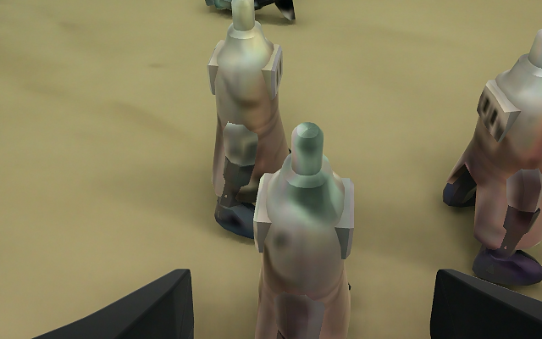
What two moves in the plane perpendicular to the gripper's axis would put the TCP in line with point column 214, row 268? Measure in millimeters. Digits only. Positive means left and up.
[23, -16]
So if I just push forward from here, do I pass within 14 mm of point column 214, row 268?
No.
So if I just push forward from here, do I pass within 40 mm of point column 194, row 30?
No.
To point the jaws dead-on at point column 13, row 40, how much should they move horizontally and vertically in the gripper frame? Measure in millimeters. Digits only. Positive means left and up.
[124, 29]
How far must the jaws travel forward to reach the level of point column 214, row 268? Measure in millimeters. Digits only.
37
